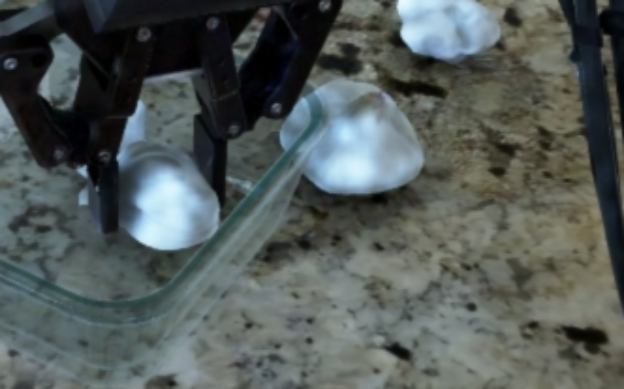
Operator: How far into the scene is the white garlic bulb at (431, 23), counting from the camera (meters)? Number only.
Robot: 0.653
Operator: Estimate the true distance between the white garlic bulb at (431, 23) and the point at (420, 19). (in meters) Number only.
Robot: 0.006
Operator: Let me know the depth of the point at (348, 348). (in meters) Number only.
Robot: 0.517
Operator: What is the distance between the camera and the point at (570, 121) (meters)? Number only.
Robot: 0.645
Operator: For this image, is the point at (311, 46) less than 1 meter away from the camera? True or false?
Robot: True.
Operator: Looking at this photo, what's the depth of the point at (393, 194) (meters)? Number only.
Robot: 0.591
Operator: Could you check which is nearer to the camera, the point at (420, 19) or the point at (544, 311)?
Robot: point at (544, 311)
